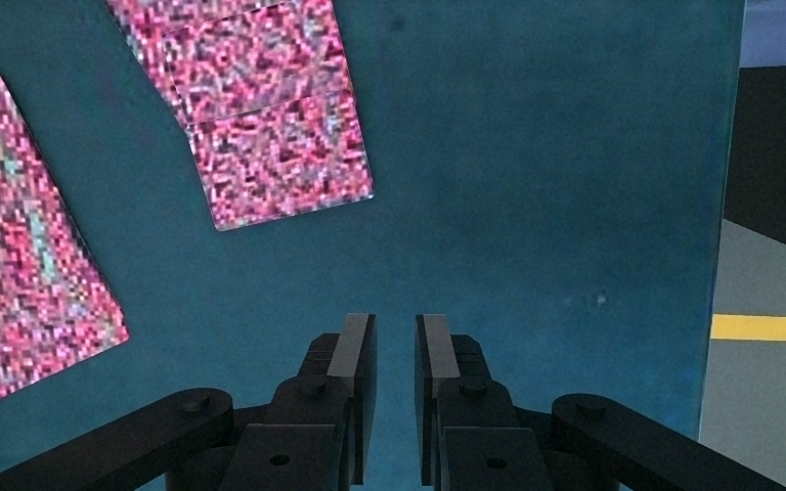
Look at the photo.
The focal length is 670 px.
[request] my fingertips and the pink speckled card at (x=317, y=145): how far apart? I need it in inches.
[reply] 8.3 inches.
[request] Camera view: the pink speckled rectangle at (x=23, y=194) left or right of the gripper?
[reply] Left.
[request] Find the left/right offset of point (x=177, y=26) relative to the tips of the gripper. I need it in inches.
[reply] 4.3 inches left.
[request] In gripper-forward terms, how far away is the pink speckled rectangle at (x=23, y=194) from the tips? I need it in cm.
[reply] 20.3 centimeters.
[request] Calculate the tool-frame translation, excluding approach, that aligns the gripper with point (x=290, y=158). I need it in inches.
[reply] 2.2 inches left, 0.9 inches up.
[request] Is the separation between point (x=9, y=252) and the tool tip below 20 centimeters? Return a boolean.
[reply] False
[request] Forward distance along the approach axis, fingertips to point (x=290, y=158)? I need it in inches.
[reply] 8.0 inches.
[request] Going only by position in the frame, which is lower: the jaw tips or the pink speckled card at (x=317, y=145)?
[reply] The jaw tips.
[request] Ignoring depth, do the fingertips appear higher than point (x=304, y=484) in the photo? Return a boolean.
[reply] True.
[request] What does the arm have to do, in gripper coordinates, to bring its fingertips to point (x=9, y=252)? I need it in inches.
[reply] 8.2 inches left, 1.1 inches down, 8.0 inches forward.
